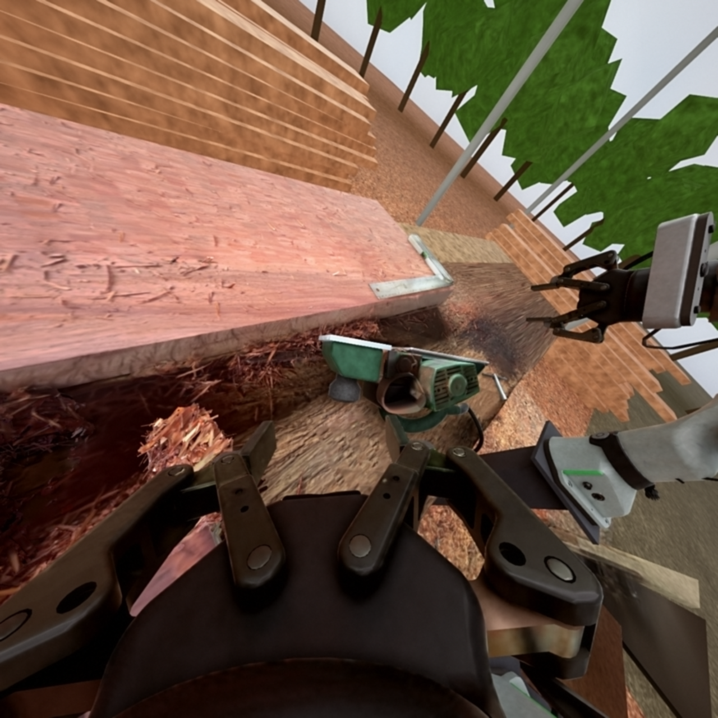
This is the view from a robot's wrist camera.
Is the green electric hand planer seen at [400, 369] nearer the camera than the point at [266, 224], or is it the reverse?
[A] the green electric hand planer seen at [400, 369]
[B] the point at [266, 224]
[A]
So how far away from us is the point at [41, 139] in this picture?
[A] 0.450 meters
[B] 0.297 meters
[B]
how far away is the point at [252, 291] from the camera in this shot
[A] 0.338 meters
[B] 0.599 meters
[A]
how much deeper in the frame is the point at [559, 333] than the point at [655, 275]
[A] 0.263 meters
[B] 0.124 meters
[B]
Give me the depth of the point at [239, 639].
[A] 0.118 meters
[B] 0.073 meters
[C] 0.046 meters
[C]
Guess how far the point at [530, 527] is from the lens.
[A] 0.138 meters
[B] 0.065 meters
[B]
